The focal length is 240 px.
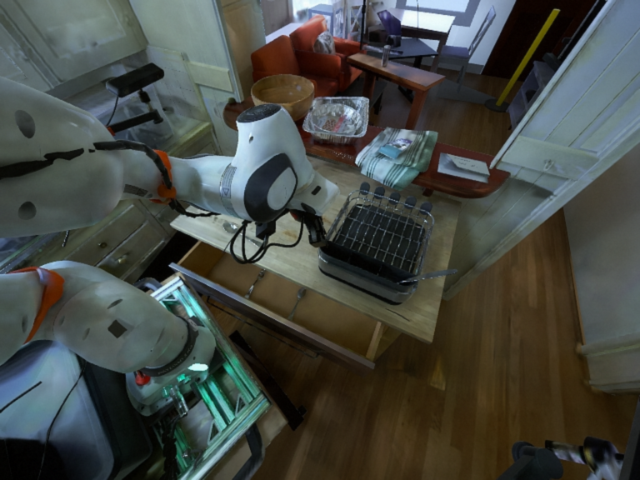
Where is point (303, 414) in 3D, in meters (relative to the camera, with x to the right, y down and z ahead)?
(-0.089, 0.952, 1.306)

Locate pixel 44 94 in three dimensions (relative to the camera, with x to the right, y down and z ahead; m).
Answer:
(-0.189, -0.100, 0.165)

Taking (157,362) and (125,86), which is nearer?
(157,362)

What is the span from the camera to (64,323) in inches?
12.92

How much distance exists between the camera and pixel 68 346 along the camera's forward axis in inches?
13.11

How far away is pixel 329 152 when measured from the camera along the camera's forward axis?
1.023 m

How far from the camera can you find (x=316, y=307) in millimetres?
1016

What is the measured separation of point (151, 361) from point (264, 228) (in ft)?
0.884

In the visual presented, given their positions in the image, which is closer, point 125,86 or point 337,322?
point 125,86

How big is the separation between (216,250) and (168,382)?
62.6cm

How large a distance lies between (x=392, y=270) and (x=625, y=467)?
520 millimetres

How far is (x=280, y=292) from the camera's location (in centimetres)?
105.4

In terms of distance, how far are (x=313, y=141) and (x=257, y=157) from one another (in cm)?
79.1

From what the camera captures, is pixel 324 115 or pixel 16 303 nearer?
pixel 16 303

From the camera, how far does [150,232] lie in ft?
4.379

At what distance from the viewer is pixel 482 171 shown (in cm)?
93.5

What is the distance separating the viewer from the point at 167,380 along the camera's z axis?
21.66 inches

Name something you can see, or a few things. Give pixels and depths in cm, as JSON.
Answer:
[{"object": "metal dish rack", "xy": [410, 201], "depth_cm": 89.5}, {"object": "green striped white towels", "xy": [399, 178], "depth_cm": 93.5}]
